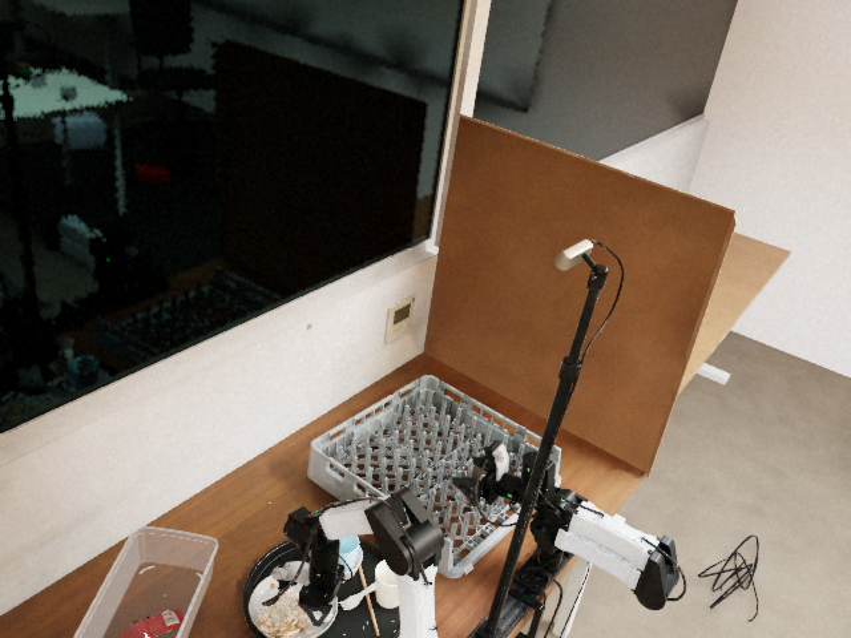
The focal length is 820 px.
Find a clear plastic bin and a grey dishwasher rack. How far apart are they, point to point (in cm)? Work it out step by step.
Clear plastic bin: pixel (136, 574), depth ≈ 175.3 cm
Grey dishwasher rack: pixel (355, 436), depth ≈ 219.1 cm
Offset across the image ≈ 49.2 cm
Depth offset = 219.1 - 175.3 = 43.8 cm
Distance = √(offset across the image² + depth offset²) = √(49.2² + 43.8²) = 65.9 cm
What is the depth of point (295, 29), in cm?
171.8
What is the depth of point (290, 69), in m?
1.752
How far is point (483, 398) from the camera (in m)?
2.494
